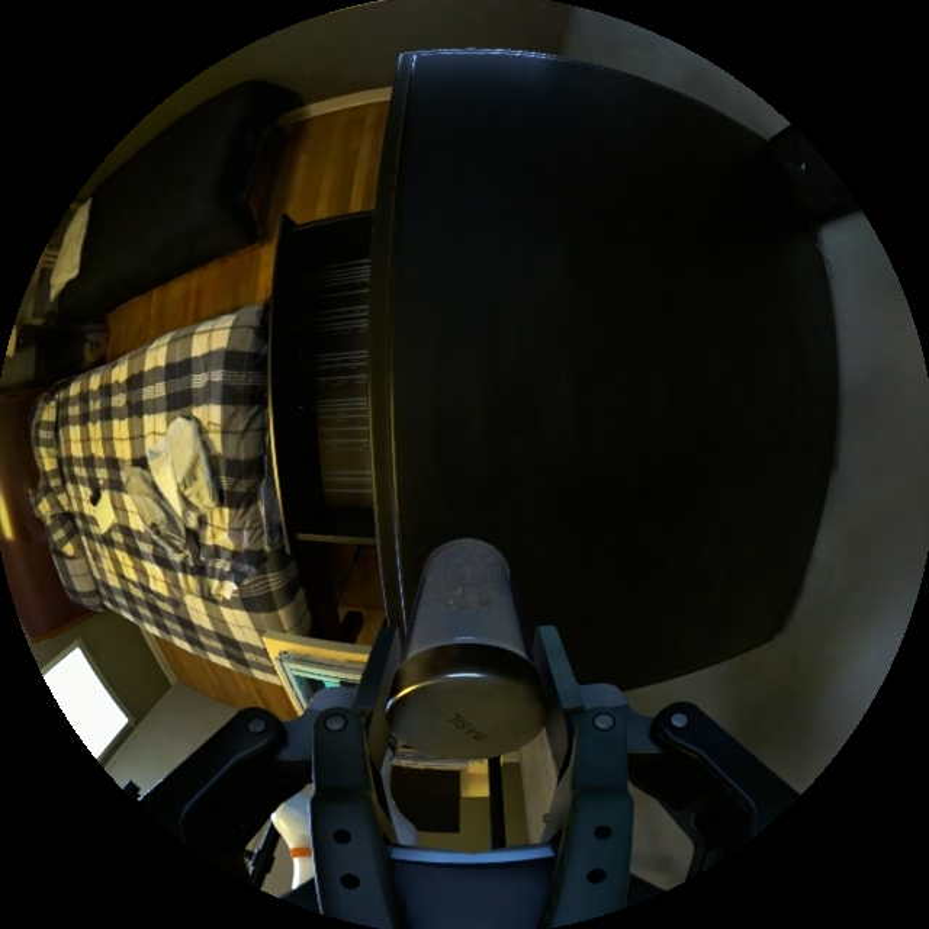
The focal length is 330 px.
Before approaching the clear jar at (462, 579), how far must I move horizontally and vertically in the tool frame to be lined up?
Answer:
It's 0.2 cm left and 2.0 cm up in the gripper's frame.
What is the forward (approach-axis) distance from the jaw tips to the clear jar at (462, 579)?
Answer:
The clear jar at (462, 579) is 1.3 cm ahead.
